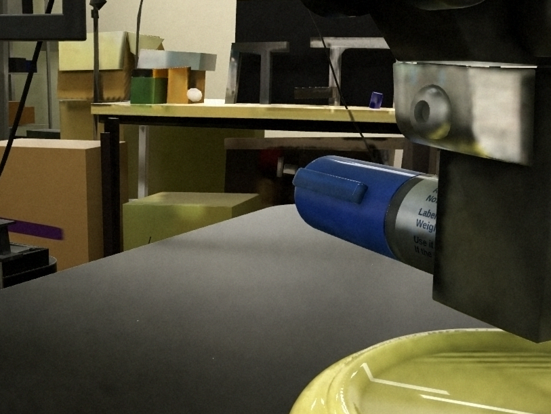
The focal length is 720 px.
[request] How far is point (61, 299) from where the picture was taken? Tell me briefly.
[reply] Its depth is about 45.3 cm.
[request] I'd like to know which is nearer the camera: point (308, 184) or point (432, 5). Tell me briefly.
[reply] Closer: point (432, 5)
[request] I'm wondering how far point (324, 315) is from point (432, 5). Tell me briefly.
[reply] Estimated: 36.2 cm.
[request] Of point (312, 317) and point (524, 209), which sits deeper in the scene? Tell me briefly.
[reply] Point (312, 317) sits farther back.
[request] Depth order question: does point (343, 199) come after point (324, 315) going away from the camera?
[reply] No.
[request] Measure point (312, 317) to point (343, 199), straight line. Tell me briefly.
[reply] It's about 29.2 cm.
